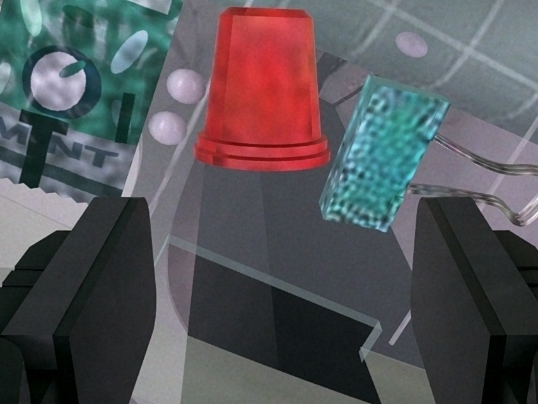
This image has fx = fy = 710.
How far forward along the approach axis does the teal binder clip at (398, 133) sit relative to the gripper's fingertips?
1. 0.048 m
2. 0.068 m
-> 2
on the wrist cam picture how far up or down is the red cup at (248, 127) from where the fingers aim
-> 0.006 m up
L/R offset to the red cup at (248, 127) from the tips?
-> 0.007 m to the left
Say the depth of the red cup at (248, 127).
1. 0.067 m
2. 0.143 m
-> 2
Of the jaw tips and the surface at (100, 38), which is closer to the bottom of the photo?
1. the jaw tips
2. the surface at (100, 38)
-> 1
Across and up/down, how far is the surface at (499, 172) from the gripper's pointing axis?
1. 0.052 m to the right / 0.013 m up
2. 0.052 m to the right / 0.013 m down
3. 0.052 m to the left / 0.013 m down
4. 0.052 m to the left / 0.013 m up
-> 2
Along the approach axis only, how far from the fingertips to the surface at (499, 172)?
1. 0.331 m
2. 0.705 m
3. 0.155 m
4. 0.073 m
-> 4
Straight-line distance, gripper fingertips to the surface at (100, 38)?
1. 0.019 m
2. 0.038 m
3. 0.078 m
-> 3
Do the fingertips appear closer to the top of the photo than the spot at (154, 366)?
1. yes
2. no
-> 1
